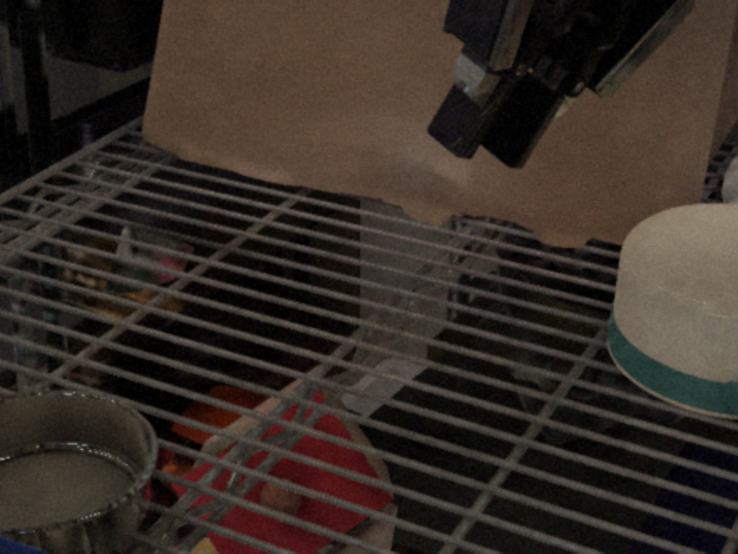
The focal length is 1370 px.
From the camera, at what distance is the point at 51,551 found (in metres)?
0.539

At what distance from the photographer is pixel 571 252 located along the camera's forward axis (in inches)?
44.94

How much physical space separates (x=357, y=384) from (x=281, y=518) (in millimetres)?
833

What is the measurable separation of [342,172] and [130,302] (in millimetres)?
182

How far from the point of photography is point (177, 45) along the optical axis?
35.42 inches

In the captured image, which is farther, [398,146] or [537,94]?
[398,146]

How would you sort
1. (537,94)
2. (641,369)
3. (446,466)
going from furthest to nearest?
(446,466) > (641,369) > (537,94)

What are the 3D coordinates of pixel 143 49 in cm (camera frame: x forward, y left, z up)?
(124.6, 20.5, 20.7)

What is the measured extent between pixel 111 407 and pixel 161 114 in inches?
13.45

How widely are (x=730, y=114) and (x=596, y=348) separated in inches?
12.21

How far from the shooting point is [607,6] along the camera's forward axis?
562 mm

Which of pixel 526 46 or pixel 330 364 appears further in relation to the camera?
pixel 330 364

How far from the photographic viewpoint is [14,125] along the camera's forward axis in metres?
1.294

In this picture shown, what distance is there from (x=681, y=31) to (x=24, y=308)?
822 mm

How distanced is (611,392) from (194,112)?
364 millimetres

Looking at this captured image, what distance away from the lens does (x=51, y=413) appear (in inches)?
24.18

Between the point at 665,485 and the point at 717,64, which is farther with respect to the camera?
the point at 717,64

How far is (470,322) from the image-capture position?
5.013 feet

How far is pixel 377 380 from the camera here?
1.426 meters

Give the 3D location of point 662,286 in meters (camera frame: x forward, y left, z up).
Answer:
(0.646, -0.139, -0.004)

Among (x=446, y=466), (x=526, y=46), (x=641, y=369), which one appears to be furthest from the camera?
(x=446, y=466)

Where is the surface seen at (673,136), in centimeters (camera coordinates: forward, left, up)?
(78.9, -17.6, 8.1)

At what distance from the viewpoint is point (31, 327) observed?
1.406m
